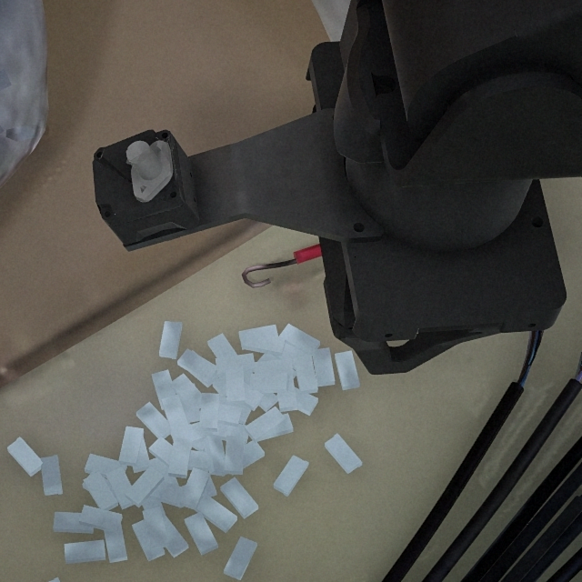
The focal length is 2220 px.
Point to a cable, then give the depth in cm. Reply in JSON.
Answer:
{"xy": [441, 507], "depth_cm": 76.0}

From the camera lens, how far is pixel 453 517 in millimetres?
766

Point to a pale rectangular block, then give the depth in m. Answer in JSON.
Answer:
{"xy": [117, 486], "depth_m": 0.765}

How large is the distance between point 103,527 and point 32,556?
2.6 centimetres

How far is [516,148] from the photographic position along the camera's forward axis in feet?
2.004

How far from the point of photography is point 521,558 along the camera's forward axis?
0.746 meters

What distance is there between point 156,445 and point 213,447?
2.0 centimetres

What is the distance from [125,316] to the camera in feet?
2.643

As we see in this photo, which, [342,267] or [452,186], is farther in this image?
[342,267]

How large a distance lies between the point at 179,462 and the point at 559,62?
23.9cm

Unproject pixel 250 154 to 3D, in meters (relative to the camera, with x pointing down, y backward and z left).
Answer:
(-0.042, -0.678, 0.012)

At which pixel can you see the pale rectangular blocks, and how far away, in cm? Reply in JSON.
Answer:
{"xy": [179, 460], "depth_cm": 76.7}

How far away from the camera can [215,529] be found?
76.4 cm

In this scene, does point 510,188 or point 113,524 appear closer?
point 510,188

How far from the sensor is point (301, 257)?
2.646 feet

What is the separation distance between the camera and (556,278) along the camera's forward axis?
0.675 m

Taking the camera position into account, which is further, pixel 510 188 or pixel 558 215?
pixel 558 215

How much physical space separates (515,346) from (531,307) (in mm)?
131

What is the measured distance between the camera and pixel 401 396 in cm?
78.9

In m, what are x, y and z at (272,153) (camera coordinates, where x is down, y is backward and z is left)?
(-0.042, -0.679, 0.006)
